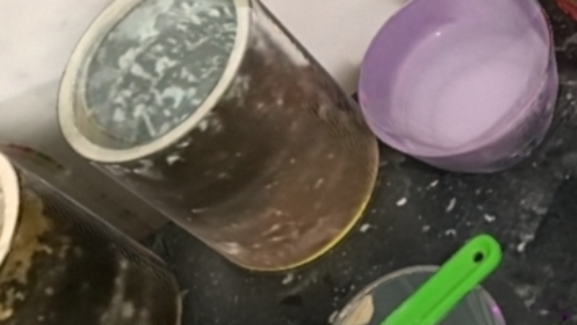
Would you say the tall brown canister at (292, 140) is wider than 15 cm? Answer in JSON.
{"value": false}
What's the biggest dimension of the tall brown canister at (292, 140) (cm)? Answer in JSON.
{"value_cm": 18}
Where along the depth axis is the tall brown canister at (292, 140), counting from the camera (cm)? Answer in JSON.
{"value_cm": 56}
